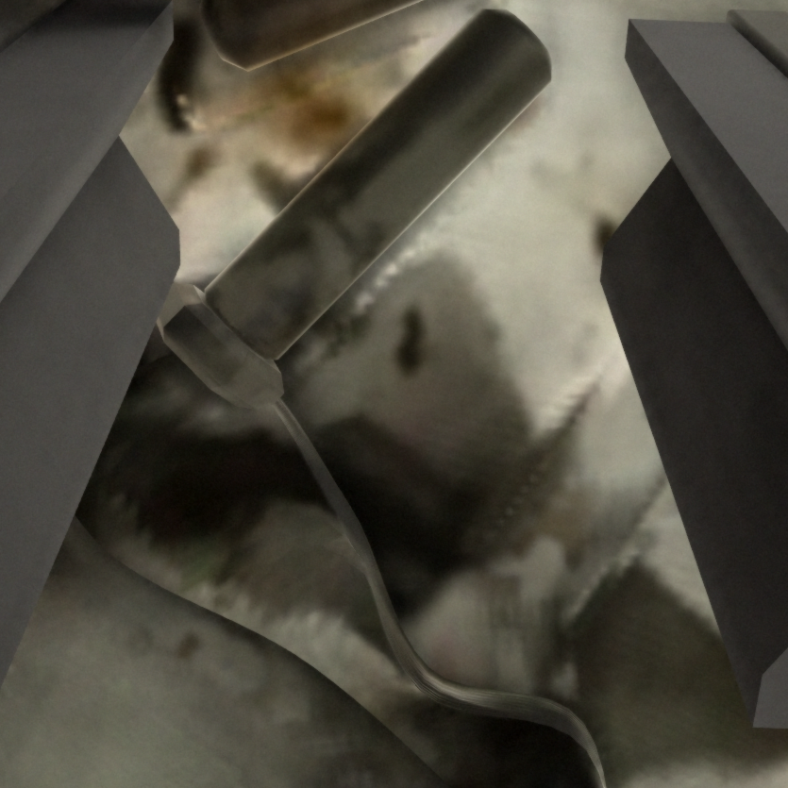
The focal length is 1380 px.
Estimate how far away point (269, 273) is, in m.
0.123
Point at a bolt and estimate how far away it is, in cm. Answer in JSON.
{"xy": [451, 104], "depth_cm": 12.1}
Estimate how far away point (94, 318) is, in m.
0.087
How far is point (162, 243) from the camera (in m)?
0.105
